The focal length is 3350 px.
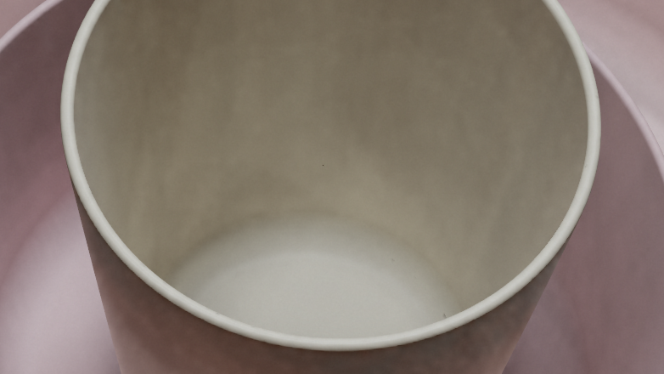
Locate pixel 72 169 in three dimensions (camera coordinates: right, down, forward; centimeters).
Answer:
(-3.6, -0.2, 46.5)

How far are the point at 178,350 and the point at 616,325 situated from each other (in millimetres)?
91

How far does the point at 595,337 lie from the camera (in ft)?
1.776

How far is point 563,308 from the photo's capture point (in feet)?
1.810

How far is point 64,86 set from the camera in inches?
18.59

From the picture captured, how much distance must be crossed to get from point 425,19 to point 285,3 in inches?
0.85

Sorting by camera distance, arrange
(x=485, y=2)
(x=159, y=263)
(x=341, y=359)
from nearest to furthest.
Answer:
1. (x=341, y=359)
2. (x=485, y=2)
3. (x=159, y=263)

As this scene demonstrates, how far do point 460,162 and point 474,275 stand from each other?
0.83 inches

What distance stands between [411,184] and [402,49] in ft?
0.103

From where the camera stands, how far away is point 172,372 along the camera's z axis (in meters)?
0.482

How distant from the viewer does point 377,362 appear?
459 millimetres

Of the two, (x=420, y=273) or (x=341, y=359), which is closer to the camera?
(x=341, y=359)

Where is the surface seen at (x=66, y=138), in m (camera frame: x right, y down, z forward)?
(-0.037, -0.007, 0.468)

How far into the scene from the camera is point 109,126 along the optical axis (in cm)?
49.8

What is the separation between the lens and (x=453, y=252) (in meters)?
0.541

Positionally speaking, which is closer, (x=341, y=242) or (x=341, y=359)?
(x=341, y=359)

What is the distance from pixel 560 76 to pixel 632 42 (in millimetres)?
111

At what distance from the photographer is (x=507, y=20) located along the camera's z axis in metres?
0.495

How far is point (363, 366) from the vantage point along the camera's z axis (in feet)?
1.509

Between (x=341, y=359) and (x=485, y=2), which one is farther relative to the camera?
(x=485, y=2)

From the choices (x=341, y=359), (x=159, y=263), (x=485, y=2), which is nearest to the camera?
(x=341, y=359)

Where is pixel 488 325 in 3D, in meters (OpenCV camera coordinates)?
(0.022, 0.019, 0.465)

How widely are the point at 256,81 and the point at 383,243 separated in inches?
1.75
